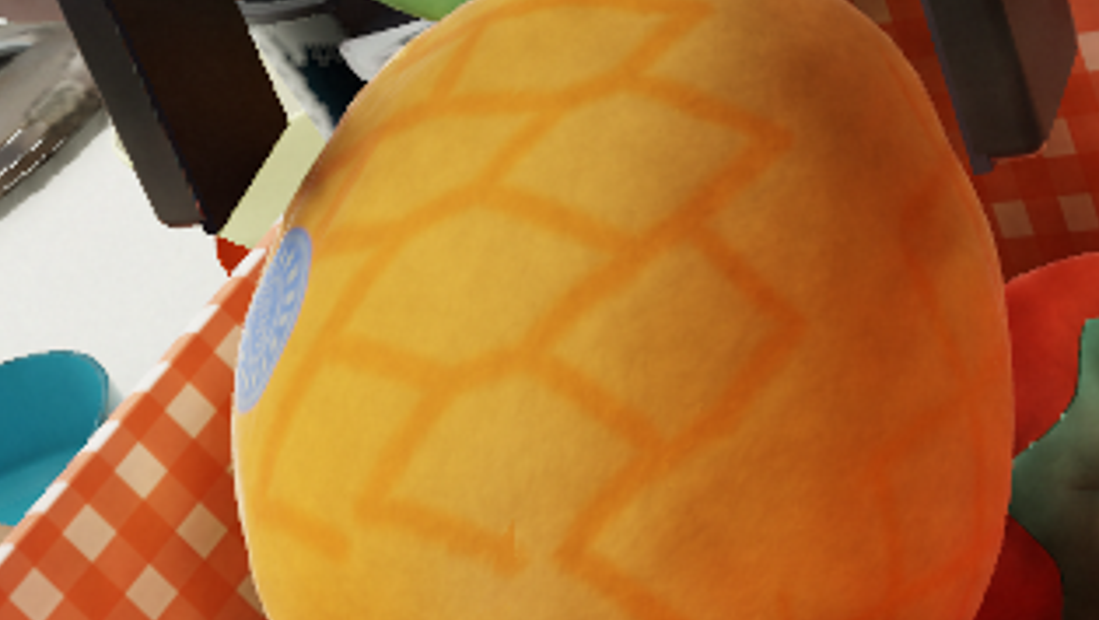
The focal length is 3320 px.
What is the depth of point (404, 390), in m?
0.33
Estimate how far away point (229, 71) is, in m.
0.36
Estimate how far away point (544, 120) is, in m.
0.34
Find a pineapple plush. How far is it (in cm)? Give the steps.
Pixel: (607, 331)
Edge pixels: (238, 355), (997, 260)
Apparent size = √((997 - 238)² + (355 - 260)²) = 765 px
Physical size ≈ 8.2 cm
Depth = focal length × physical size / apparent size = 3320 × 8.2 / 765 = 35.6 cm
